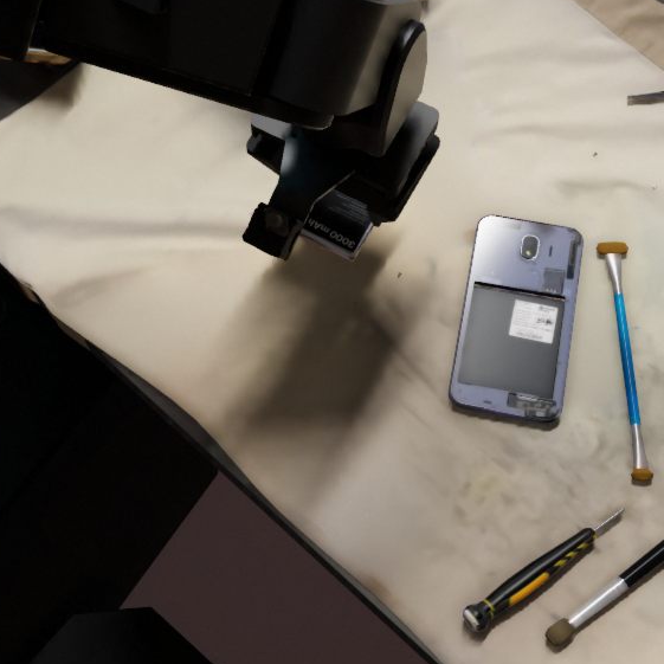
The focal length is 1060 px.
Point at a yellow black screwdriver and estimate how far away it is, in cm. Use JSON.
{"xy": [548, 563], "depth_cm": 68.0}
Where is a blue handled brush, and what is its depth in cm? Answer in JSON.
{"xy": [611, 250], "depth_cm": 77.3}
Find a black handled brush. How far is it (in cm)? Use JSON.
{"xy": [556, 632], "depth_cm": 66.8}
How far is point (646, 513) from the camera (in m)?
0.705
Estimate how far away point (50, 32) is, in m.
0.477
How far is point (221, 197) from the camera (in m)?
0.817
